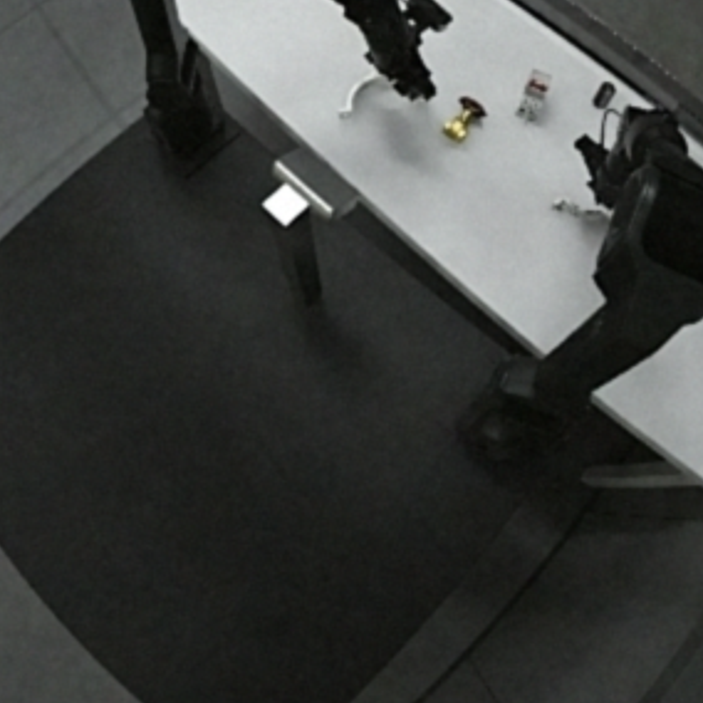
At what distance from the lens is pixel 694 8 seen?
767 mm

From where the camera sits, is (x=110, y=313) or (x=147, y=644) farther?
(x=110, y=313)

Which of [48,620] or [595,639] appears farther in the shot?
[48,620]

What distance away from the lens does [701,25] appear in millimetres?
757

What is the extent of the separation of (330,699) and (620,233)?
64.1 centimetres

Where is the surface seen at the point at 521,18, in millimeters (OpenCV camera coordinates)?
(302, -605, 864)

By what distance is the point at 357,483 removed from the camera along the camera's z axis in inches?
27.35

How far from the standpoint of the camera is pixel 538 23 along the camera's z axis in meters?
0.86

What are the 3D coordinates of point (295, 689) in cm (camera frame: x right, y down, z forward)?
(-9.0, 43.3, 63.7)

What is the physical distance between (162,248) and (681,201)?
2.180ft

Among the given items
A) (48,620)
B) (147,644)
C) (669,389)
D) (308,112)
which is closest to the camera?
(147,644)

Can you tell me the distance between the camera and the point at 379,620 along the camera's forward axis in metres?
0.66

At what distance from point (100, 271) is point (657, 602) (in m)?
0.96

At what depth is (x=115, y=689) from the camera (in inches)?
51.96

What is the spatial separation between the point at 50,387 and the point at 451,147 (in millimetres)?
691

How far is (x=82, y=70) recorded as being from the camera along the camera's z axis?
171.1cm

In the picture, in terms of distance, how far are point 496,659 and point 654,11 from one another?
136.0 centimetres

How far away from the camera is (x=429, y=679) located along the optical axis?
4.345 ft

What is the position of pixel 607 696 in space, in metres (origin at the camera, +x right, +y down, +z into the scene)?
(0.322, 0.541, 0.678)

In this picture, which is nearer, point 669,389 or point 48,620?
point 669,389

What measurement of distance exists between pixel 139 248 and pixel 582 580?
39.96 inches

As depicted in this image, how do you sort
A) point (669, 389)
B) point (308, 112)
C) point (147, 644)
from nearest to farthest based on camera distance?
point (147, 644), point (669, 389), point (308, 112)

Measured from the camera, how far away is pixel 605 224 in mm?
777
